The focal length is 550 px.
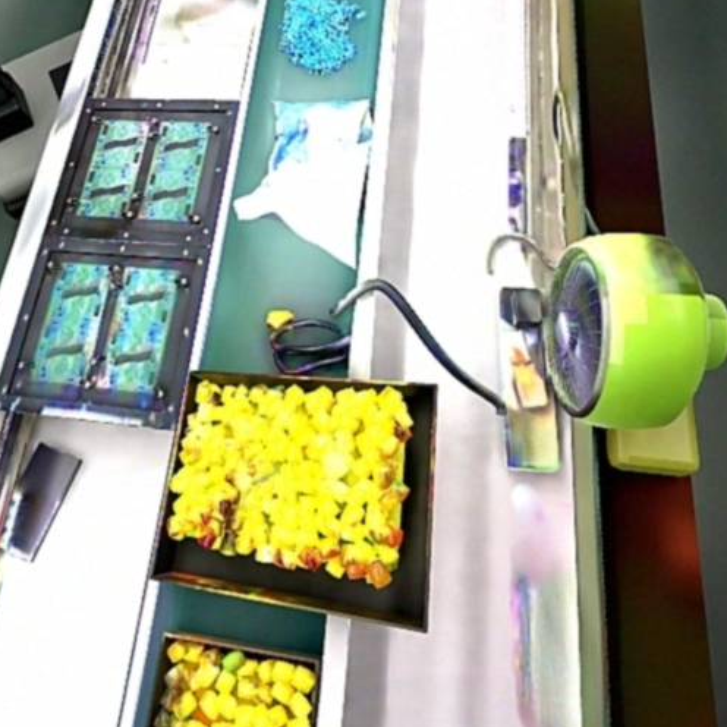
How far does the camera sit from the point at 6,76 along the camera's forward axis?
4.547 feet

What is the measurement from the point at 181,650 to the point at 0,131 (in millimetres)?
1525

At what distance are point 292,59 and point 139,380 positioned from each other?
55.2cm

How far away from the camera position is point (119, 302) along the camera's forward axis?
0.74 meters

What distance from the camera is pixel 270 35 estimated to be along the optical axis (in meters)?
0.85

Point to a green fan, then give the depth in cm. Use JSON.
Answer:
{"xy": [654, 312], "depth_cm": 47.9}

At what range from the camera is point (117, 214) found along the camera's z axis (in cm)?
77.5

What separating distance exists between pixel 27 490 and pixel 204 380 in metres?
0.34

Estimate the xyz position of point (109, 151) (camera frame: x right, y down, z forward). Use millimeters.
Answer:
(-404, -337, 804)

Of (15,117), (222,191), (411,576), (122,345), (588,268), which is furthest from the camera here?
(15,117)

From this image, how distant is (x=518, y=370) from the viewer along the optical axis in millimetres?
782

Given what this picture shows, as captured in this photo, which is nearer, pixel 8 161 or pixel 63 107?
pixel 63 107

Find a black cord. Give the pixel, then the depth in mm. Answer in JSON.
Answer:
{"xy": [374, 282], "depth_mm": 689}

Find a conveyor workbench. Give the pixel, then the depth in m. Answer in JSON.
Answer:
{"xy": [81, 74], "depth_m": 0.837}

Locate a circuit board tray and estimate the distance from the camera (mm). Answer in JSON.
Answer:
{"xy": [104, 331], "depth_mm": 729}

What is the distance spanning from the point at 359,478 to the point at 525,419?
297mm

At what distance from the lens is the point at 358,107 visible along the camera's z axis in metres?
0.75

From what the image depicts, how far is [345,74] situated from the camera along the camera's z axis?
0.82 meters

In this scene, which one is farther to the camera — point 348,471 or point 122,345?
point 122,345

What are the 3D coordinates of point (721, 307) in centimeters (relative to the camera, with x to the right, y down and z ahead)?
(31.9, -5.5, 53.9)

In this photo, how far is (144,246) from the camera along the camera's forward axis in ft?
2.48
